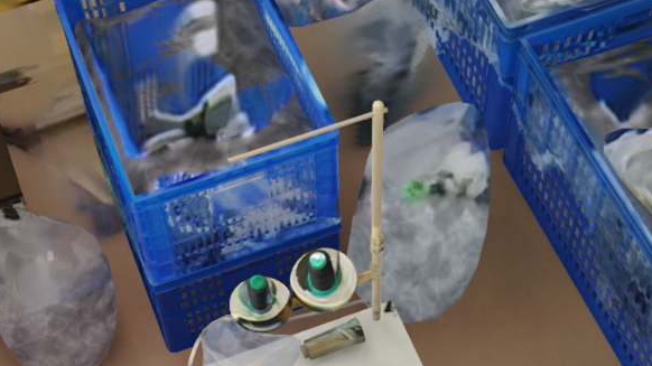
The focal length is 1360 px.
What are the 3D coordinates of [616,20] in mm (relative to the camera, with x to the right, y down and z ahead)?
(743, -415, 3475)

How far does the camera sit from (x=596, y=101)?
3341 mm

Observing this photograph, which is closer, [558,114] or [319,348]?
[319,348]

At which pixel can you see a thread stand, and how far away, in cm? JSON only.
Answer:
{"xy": [374, 274], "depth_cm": 250.7}

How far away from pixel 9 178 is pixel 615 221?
1447mm

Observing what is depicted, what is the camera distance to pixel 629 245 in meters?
3.208

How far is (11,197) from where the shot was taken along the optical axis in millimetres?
3243

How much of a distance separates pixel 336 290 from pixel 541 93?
1.177 m

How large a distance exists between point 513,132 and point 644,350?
709 mm

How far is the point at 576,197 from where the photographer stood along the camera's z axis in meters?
3.427

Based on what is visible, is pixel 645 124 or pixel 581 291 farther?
pixel 581 291

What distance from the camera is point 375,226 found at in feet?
7.773

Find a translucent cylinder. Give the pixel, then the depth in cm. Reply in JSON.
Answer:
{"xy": [352, 331], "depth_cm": 262.1}

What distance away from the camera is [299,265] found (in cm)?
249.9

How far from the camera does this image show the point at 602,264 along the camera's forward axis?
3.377 m

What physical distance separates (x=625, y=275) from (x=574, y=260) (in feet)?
1.004

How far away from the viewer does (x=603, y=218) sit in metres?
3.268

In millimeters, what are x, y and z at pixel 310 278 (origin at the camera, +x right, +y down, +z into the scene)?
(-27, 171, 2439)

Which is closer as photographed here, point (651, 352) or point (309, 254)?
point (309, 254)

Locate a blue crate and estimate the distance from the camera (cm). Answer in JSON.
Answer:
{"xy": [567, 116], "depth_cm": 326.5}
